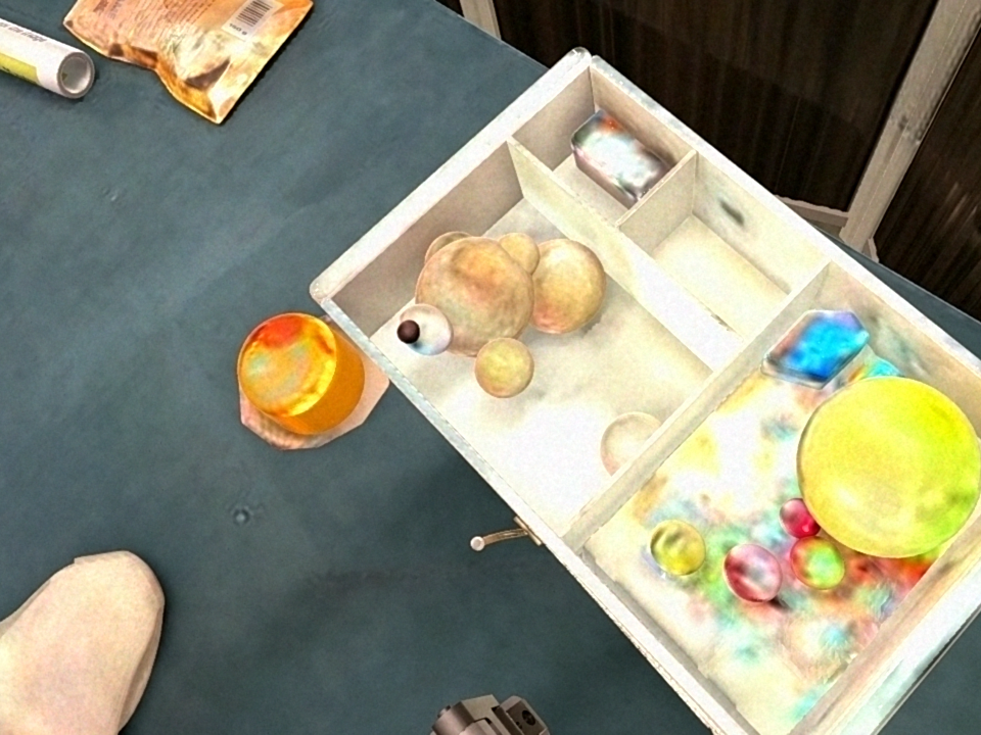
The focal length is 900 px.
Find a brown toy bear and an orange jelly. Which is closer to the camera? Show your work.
Brown toy bear: pixel (560, 290), depth ≈ 30.4 cm
Orange jelly: pixel (324, 381), depth ≈ 52.7 cm
Comparison: 30.4 < 52.7
Closer: brown toy bear
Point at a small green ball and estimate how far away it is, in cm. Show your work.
Position in the image: (816, 571)
Edge pixels: (817, 536), (817, 589)
Size in the image = 589 - 536 = 53 px
Physical size ≈ 1.5 cm
Distance from the camera = focal length · physical size / size in the image = 900 · 1.5 / 53 = 25.5 cm
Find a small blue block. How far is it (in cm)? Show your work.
Position in the image: (816, 357)
Edge pixels: (784, 380), (852, 312)
Size in the image = √((852 - 784)² + (380 - 312)²) = 96 px
Physical size ≈ 2.9 cm
Distance from the camera = focal length · physical size / size in the image = 900 · 2.9 / 96 = 27.2 cm
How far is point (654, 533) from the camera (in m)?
0.272
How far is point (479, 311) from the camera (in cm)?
29.3
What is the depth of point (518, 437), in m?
0.317
